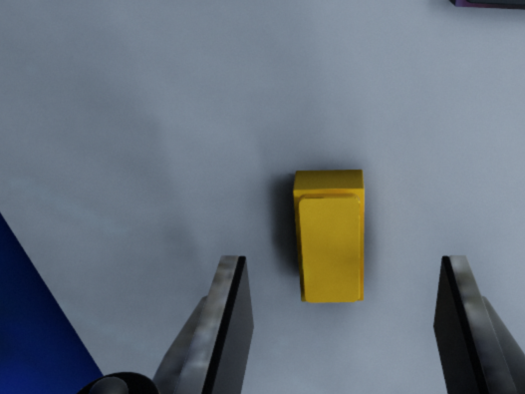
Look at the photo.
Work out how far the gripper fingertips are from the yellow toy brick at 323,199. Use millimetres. 21
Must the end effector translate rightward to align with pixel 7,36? No.
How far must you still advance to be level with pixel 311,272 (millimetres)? 13
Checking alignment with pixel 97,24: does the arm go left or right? left
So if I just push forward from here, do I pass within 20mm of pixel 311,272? Yes.
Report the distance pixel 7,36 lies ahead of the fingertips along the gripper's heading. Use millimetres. 25
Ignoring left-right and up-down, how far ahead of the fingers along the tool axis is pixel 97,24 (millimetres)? 25
